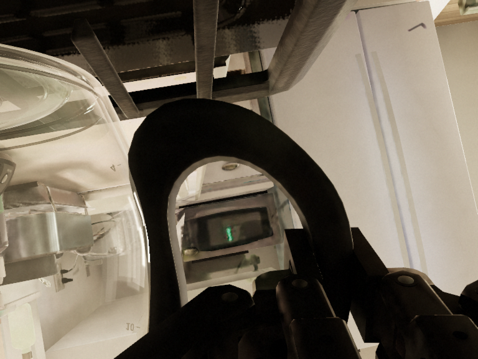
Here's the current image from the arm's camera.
The forward offset of the stove grate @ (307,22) from the gripper's fingertips along the tool axis is 78 millimeters.
